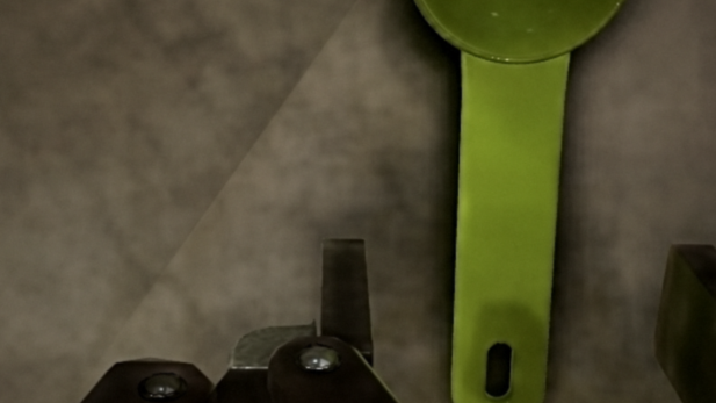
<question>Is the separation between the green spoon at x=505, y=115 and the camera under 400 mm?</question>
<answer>Yes.</answer>
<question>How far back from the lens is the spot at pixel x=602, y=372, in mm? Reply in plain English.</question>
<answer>The depth is 205 mm.</answer>
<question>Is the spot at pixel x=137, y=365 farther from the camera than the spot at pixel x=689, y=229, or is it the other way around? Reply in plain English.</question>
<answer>The spot at pixel x=689, y=229 is farther.</answer>
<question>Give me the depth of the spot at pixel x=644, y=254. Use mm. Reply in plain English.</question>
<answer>Roughly 203 mm from the viewpoint.</answer>
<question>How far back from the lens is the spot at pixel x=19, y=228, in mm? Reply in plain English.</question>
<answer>About 204 mm.</answer>
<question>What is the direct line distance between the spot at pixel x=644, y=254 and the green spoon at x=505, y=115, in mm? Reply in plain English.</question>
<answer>Around 44 mm.</answer>
